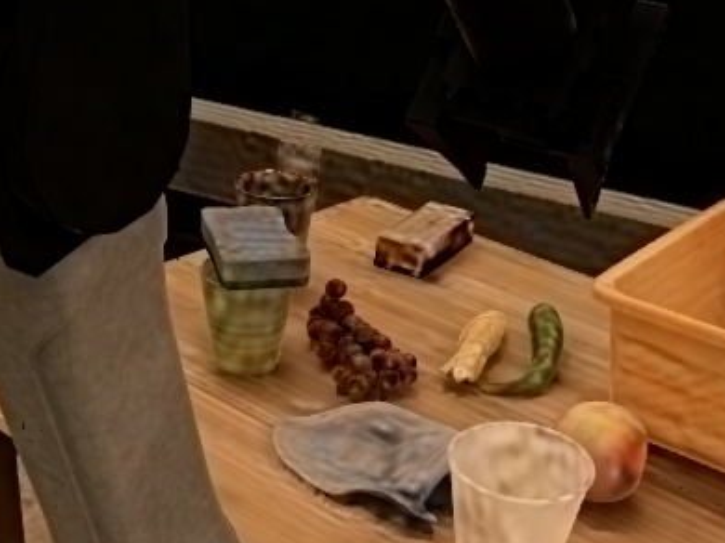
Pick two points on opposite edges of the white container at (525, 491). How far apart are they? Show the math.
True size ~ 7.1 cm
Opposite edges: (454, 520), (573, 520)
Apparent size = 573 - 454 = 119 px
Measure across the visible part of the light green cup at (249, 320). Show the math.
True size ~ 6.6 cm
Opposite edges: (204, 311), (286, 328)
Apparent size = sqrt((286 - 204)**2 + (328 - 311)**2) = 84 px
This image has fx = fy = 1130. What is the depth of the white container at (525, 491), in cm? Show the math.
Depth = focal length * true size / apparent size = 1130 * 7.1 / 119 = 67.4 cm
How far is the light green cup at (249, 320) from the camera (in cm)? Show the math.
Depth = focal length * true size / apparent size = 1130 * 6.6 / 84 = 88.8 cm
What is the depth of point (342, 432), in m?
0.845
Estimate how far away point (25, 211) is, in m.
0.298
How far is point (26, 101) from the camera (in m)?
0.272
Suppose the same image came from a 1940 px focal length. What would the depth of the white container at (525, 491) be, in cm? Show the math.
Depth = focal length * true size / apparent size = 1940 * 7.1 / 119 = 115.7 cm
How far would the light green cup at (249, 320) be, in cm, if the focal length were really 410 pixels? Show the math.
Depth = focal length * true size / apparent size = 410 * 6.6 / 84 = 32.2 cm
